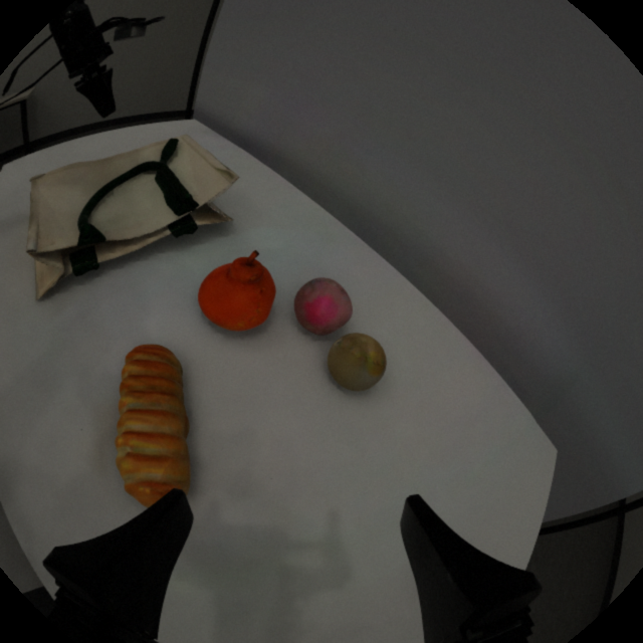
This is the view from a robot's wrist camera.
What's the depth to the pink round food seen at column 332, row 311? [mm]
316 mm
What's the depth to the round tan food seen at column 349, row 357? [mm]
292 mm
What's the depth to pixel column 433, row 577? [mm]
62 mm
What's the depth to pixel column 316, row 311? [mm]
309 mm
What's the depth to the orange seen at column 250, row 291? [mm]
284 mm
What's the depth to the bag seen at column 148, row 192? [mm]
344 mm
